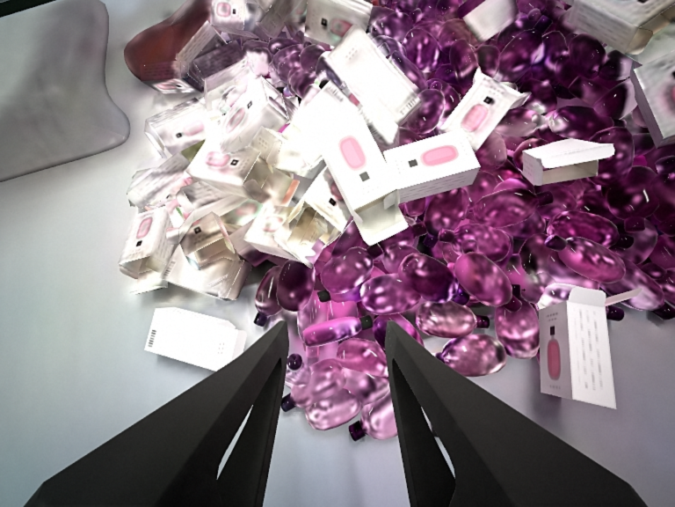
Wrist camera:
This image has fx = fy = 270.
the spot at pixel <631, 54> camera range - 27.7 centimeters
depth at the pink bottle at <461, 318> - 27.9 centimeters
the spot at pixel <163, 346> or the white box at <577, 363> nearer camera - The white box at <577, 363>
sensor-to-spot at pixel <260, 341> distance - 8.7 centimeters
